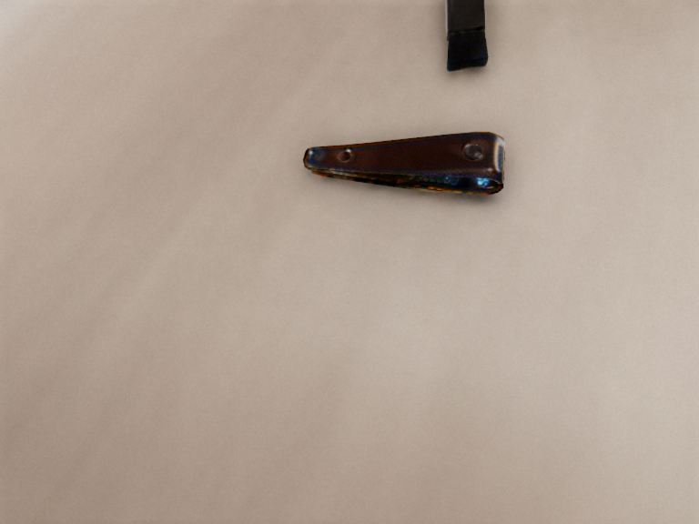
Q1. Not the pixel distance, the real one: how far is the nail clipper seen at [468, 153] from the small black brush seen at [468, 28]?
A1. 55 millimetres or so.

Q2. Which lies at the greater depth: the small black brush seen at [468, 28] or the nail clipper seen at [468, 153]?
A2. Farther: the small black brush

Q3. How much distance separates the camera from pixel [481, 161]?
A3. Close to 107 millimetres.

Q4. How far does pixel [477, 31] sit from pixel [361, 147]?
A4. approx 57 millimetres

